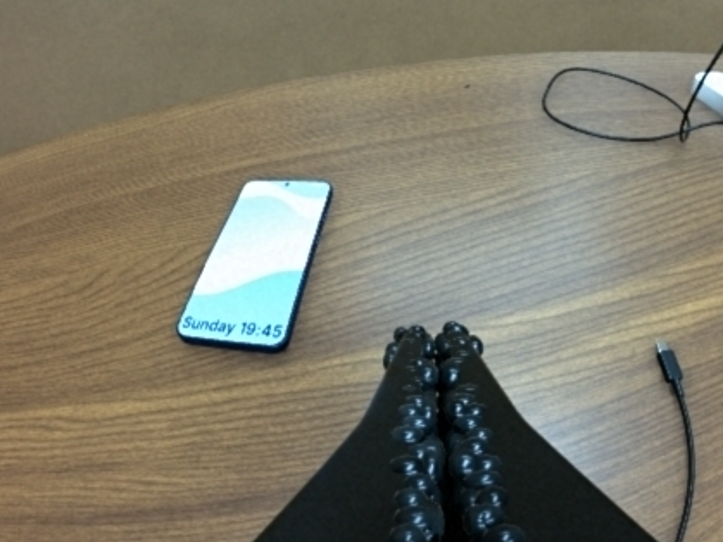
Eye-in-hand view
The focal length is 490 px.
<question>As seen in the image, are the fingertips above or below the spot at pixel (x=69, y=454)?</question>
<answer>above</answer>
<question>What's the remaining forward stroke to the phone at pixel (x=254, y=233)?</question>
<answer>0.214 m</answer>
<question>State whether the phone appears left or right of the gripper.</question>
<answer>left</answer>
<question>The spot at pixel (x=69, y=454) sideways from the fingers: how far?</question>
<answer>left 0.209 m</answer>
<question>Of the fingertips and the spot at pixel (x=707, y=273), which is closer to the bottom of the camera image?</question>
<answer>the fingertips</answer>
